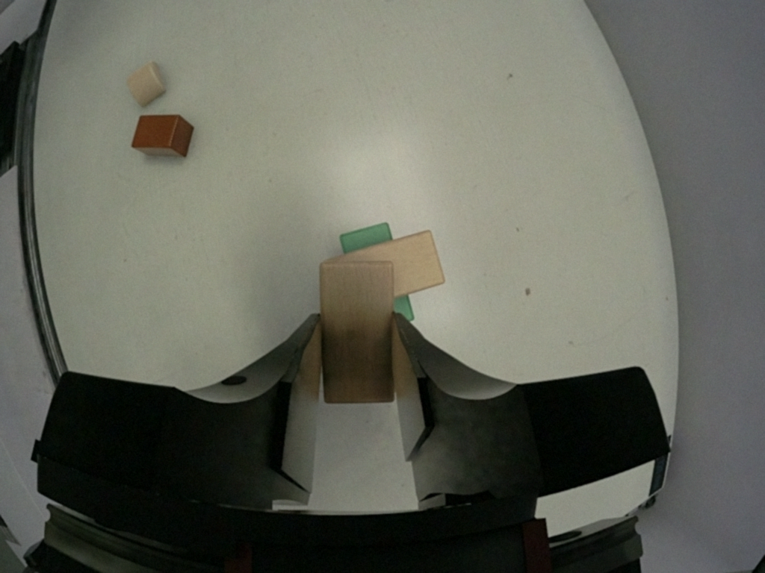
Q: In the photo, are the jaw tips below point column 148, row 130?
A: yep
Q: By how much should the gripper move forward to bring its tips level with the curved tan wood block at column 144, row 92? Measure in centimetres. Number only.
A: 21.6
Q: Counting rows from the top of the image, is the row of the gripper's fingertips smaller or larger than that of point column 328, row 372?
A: smaller
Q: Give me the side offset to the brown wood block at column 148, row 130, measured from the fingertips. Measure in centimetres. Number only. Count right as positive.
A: -17.9
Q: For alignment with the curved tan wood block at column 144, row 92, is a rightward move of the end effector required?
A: nope
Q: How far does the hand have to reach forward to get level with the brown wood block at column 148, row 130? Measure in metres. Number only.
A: 0.168
